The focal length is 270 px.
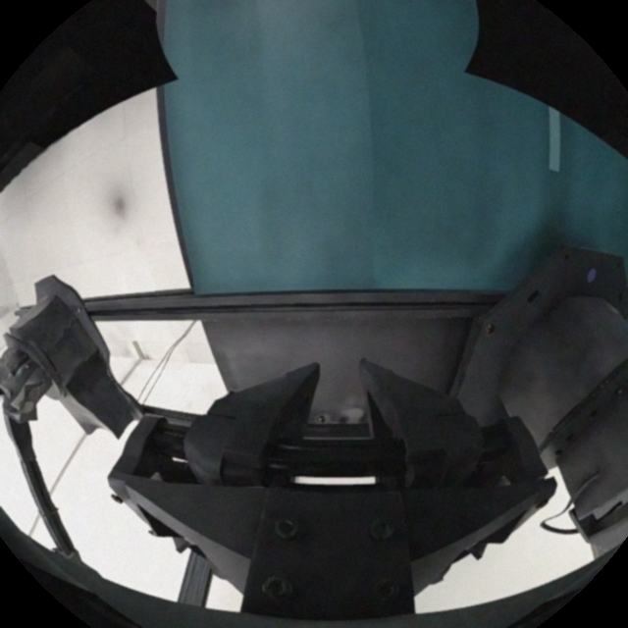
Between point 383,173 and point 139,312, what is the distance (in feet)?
0.730

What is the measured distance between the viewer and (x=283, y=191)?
15.6cm

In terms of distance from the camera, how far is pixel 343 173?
0.483ft

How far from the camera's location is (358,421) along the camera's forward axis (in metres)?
0.275

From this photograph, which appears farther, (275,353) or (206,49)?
(275,353)

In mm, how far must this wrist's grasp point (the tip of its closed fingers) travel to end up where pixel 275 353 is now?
91

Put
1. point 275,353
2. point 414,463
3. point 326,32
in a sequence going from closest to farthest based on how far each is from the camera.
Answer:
point 414,463 → point 326,32 → point 275,353

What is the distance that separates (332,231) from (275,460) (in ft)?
0.455

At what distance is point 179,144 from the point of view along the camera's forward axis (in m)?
0.140

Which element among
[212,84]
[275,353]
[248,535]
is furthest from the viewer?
[275,353]

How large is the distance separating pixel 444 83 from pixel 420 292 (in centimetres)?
14.4

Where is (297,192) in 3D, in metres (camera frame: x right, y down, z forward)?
(-0.010, -0.077, 0.156)

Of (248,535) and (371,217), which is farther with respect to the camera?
(371,217)

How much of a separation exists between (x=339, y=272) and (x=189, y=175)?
0.126m

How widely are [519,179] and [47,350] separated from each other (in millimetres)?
422

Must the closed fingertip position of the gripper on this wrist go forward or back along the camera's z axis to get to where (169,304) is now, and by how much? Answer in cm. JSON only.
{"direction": "forward", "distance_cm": 3.1}

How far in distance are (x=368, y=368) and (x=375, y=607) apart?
0.116 m

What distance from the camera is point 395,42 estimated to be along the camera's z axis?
3.78 inches

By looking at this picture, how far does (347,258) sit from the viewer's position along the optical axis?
17.6 centimetres

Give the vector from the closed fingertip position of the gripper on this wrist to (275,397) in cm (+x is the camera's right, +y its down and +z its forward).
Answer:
(-2.9, -0.2, -6.4)

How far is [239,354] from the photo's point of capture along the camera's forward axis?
23.7cm

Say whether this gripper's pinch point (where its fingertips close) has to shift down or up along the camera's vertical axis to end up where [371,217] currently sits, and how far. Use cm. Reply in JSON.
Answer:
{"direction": "up", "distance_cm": 9.4}

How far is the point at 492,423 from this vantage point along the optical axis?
0.206 meters

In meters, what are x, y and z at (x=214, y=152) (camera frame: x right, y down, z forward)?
(-0.065, -0.106, 0.143)

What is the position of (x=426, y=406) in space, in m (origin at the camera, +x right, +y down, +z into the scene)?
(0.037, 0.031, 0.079)

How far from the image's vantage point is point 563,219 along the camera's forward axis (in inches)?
5.39

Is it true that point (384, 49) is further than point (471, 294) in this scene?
No
